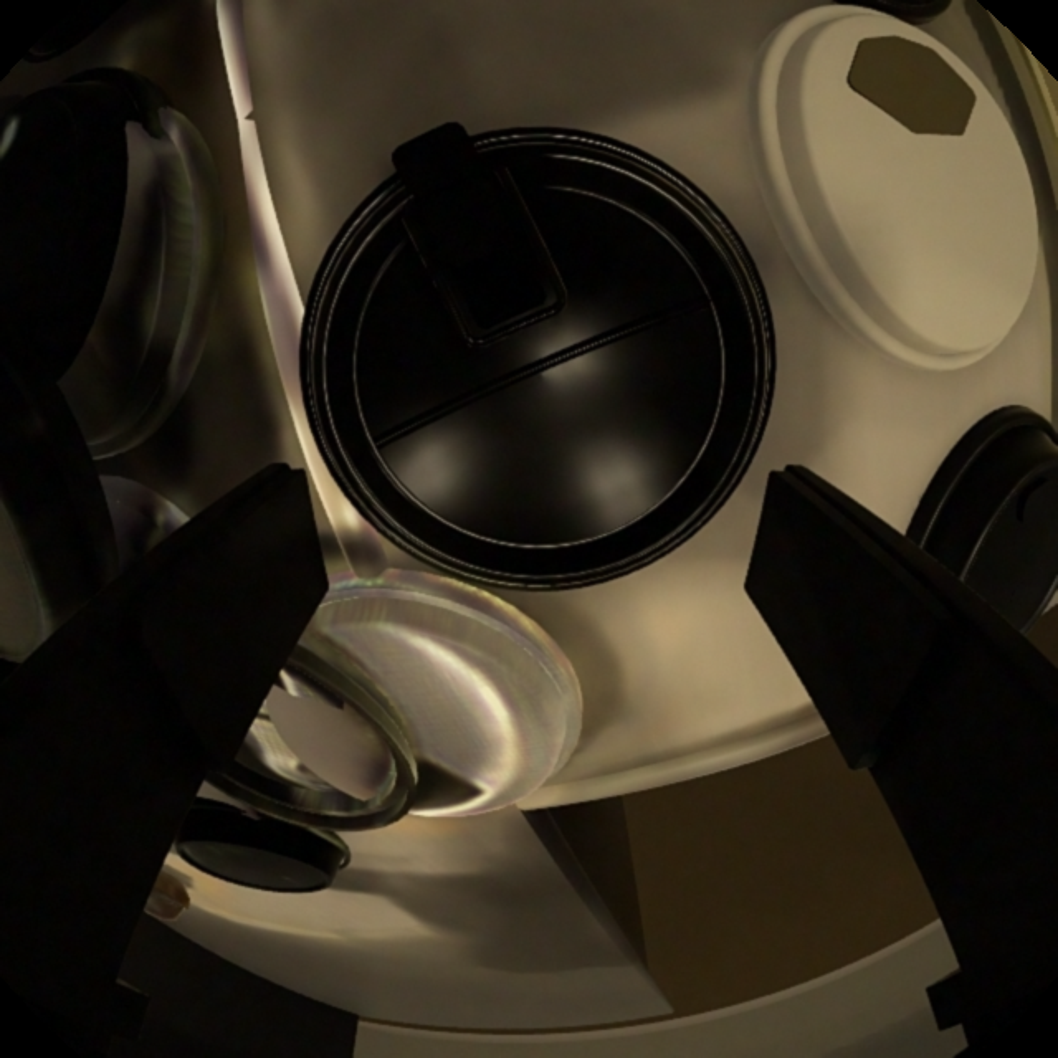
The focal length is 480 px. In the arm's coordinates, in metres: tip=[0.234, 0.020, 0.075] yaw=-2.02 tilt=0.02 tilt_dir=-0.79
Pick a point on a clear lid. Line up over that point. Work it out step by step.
Clear lid: pixel (162, 336)
Where the gripper would land: (537, 499)
Gap right in the image ≈ -0.074 m
Gap up in the image ≈ 0.036 m
Image right, in the arm's axes = (cos(yaw), sin(yaw)) = (cos(-2.02), sin(-2.02)) = (-0.434, -0.901)
Image up, in the arm's axes = (-sin(yaw), cos(yaw)) = (0.901, -0.434)
Move = gap right * image right + gap up * image up = -0.074 * (-0.434, -0.901) + 0.036 * (0.901, -0.434) = (0.065, 0.051) m
Target = tip + move = (0.234, 0.020) + (0.065, 0.051) = (0.299, 0.071) m
Distance to move = sqrt(0.065^2 + 0.051^2) = 0.083 m
Lined up before moving (within 0.02 m)? 0.083 >= 0.02, so no
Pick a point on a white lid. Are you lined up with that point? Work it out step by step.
White lid: pixel (895, 200)
Where the gripper would land: (537, 499)
Gap right in the image ≈ 0.066 m
Gap up in the image ≈ 0.063 m
Image right, in the arm's axes = (cos(yaw), sin(yaw)) = (cos(-2.02), sin(-2.02)) = (-0.434, -0.901)
Image up, in the arm's axes = (-sin(yaw), cos(yaw)) = (0.901, -0.434)
Move = gap right * image right + gap up * image up = 0.066 * (-0.434, -0.901) + 0.063 * (0.901, -0.434) = (0.028, -0.087) m
Target = tip + move = (0.234, 0.020) + (0.028, -0.087) = (0.262, -0.067) m
Distance to move = sqrt(0.028^2 + (-0.087)^2) = 0.091 m
Lined up (within 0.02 m)? 0.091 >= 0.02, so no
